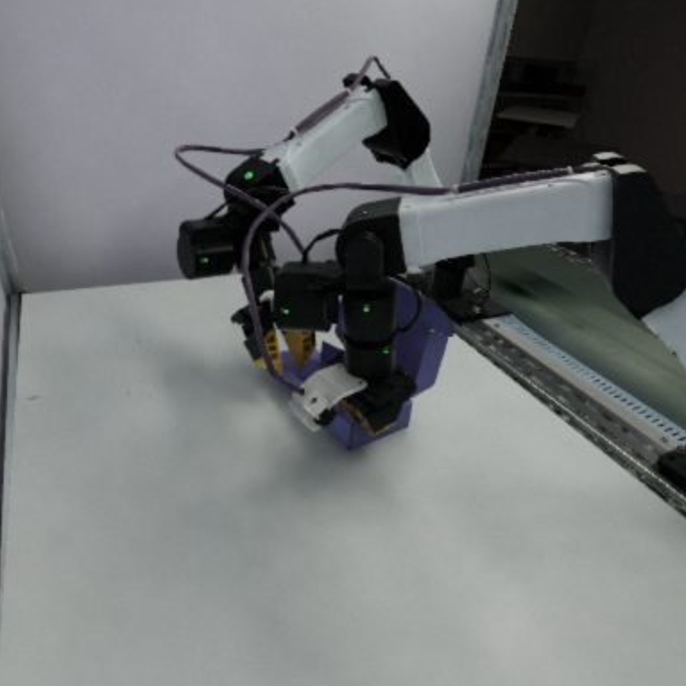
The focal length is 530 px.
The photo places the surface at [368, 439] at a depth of 0.667 metres.
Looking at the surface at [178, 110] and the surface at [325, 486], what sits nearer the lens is the surface at [325, 486].
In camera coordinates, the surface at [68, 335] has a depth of 0.838 metres.
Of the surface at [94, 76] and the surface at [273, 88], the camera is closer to the surface at [94, 76].
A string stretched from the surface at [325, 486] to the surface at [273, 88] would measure 0.805 metres.
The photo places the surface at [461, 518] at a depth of 0.574 metres.
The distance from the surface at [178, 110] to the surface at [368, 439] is 0.721 metres.
